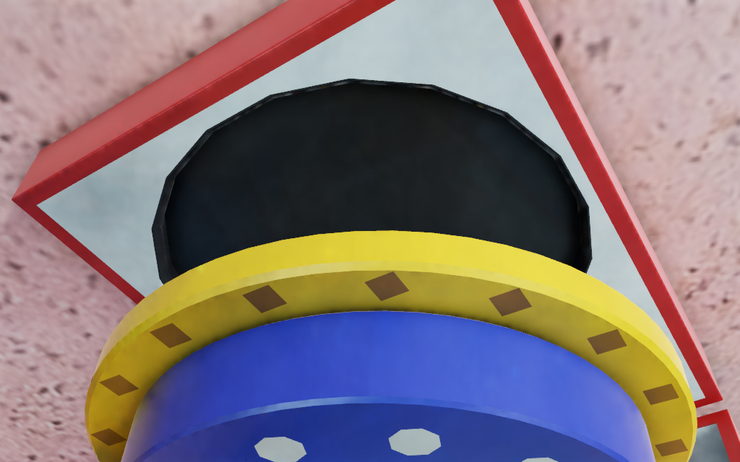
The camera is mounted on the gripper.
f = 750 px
Operator: From the camera, how far is point <128, 157>? (Unit: cm) A rough figure will do. Tell me briefly.
Robot: The camera is 12 centimetres from point <128, 157>.
Operator: What's the as-the-crow-flies distance from point <561, 207> to point <342, 260>? (Unit: cm) A rough figure will do. Tell me briefly.
Robot: I get 7 centimetres.
Operator: Determine the distance from point <128, 157> to point <457, 118>. (Unit: cm) A rough figure will do. Tell me briefly.
Robot: It comes to 5 centimetres.
Operator: Which sits in front relative to the camera, point <561, 207> or point <586, 369>? Tell me briefly.
Robot: point <586, 369>
Operator: how much farther is point <583, 256> compared to point <342, 260>
(Unit: cm) A rough figure will do. Tell me briefly.
Robot: 6 centimetres.
Operator: How far off is point <457, 118> from whoever took this picture? (Unit: cm) A rough figure will do. Tell me briefly.
Robot: It's roughly 12 centimetres from the lens.
